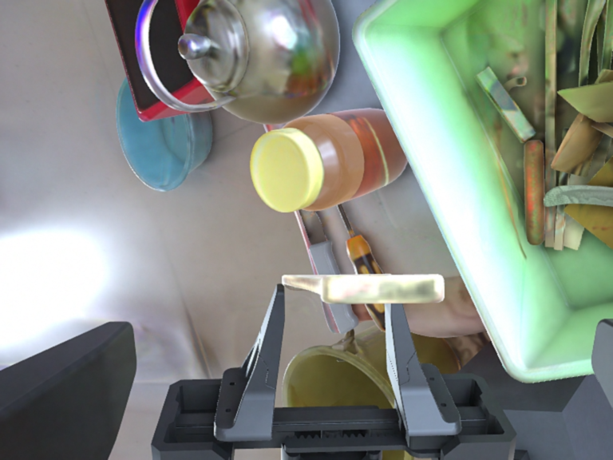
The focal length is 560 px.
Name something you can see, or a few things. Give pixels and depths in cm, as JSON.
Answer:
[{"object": "steel kettle", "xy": [310, 48], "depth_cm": 54.4}, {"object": "short flat mottled strip", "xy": [487, 81], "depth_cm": 47.6}, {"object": "light wooden spatula", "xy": [413, 286], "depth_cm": 11.0}, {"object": "long narrow strip", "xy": [553, 13], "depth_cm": 44.2}, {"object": "kettle lid", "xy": [219, 65], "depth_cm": 54.2}]

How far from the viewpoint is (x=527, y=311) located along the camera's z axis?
457 millimetres

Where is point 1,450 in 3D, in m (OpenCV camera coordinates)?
(-0.036, 0.026, 0.066)

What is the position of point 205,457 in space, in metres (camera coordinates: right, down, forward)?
(-0.050, 0.113, 0.280)

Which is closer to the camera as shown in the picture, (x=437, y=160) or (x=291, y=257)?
(x=437, y=160)

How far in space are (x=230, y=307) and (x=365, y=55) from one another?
1.25 metres

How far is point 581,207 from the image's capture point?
459 millimetres

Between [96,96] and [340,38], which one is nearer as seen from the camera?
[340,38]

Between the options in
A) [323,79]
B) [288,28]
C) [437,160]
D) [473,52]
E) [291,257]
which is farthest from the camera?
[291,257]

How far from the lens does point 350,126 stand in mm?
500

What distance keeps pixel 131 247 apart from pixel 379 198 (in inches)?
56.90

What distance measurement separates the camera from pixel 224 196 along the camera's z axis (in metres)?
1.50

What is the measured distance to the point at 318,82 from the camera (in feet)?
1.87

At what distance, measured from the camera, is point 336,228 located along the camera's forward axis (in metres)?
0.66

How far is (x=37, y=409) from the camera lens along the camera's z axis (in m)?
0.07

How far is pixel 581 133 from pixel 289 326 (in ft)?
3.64

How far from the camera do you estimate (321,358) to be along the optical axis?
113.5 cm

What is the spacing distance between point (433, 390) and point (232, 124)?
118.1cm
